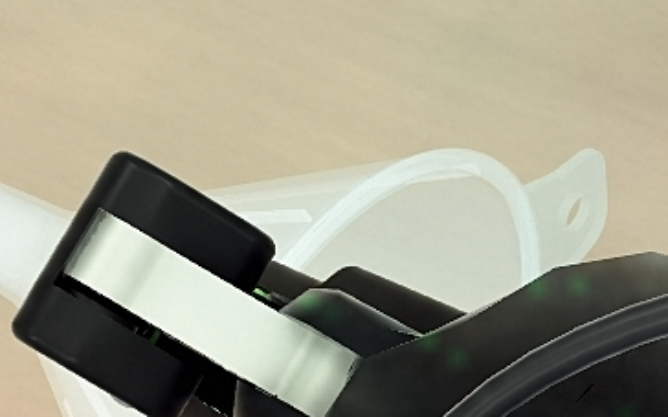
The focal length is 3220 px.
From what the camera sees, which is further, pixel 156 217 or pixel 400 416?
pixel 156 217

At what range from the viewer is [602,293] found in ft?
1.22

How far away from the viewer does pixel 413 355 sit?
37.8 centimetres

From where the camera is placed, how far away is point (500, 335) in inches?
14.59

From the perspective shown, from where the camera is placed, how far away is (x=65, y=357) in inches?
15.55

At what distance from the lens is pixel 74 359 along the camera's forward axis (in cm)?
39.5

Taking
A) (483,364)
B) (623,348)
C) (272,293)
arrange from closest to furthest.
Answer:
(623,348) < (483,364) < (272,293)

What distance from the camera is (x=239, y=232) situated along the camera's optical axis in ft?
1.31

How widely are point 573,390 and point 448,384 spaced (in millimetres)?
21

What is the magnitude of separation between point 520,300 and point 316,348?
29mm

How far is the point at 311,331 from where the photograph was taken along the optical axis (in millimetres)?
394

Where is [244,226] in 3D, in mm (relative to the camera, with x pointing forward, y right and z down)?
(400, -11, 2)

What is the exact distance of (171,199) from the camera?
1.302 feet

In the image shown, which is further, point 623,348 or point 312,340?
point 312,340

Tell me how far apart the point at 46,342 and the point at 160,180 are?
0.02 metres

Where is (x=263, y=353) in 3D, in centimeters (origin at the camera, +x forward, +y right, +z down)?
(39.4, -0.9, 1.8)

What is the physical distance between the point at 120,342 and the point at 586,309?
0.06 metres

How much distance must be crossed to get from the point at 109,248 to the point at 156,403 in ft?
0.07

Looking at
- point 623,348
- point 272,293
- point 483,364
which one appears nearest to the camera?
point 623,348

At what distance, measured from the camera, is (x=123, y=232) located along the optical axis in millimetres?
396

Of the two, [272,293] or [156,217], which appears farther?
[272,293]

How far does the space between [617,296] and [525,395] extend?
0.113 ft

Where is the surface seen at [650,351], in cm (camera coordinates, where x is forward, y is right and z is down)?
(35.2, 3.5, 1.6)
